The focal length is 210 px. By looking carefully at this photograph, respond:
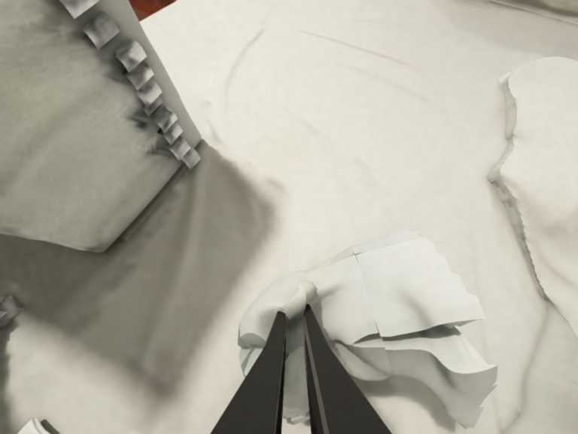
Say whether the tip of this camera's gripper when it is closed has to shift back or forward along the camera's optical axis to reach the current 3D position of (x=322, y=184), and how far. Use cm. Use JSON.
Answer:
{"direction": "forward", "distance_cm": 18.6}

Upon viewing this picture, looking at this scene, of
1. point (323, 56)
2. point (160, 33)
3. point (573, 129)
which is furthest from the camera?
point (160, 33)

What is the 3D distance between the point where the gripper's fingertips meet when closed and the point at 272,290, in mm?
22

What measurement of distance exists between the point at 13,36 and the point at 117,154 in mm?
102

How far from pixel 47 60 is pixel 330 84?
14.96 inches

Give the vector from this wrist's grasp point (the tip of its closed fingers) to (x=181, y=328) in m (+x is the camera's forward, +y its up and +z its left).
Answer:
(0.108, -0.067, 0.121)

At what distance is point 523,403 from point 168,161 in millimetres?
475

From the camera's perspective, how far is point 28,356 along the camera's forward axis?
0.722 ft

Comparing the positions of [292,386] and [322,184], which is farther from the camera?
[322,184]

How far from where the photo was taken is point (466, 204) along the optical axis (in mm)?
297

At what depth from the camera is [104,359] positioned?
219 mm

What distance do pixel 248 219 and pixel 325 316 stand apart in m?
0.180

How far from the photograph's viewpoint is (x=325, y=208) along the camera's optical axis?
0.962 feet

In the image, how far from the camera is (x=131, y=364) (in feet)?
0.714

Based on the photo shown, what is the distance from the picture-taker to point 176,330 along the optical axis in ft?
0.756

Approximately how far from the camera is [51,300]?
24.2cm

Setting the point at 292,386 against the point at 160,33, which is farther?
the point at 160,33

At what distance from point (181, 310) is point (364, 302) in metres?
0.206

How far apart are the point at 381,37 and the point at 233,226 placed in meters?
0.530

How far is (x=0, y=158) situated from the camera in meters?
0.151

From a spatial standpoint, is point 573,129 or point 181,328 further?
point 573,129

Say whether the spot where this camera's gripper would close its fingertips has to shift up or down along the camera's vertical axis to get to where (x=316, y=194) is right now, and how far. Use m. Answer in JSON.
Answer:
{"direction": "up", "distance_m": 0.087}

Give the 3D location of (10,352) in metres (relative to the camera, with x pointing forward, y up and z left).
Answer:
(0.221, -0.141, 0.290)

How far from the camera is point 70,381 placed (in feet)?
0.693

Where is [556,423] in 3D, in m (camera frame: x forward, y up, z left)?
(0.177, -0.172, -0.223)

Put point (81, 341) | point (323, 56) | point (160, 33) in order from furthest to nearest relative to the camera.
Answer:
point (160, 33)
point (323, 56)
point (81, 341)

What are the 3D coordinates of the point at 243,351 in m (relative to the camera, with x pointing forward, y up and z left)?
(0.144, -0.091, 0.031)
